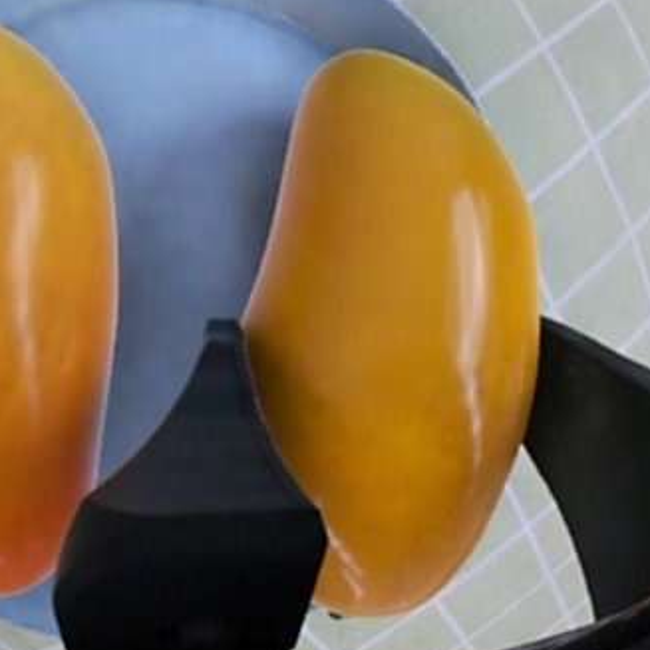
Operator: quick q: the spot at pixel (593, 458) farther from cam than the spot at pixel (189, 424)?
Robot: Yep
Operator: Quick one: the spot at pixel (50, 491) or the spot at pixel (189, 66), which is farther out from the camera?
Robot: spot at pixel (189, 66)
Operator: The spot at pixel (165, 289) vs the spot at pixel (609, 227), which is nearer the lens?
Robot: spot at pixel (165, 289)
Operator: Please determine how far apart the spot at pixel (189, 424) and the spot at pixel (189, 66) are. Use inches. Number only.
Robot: 3.7
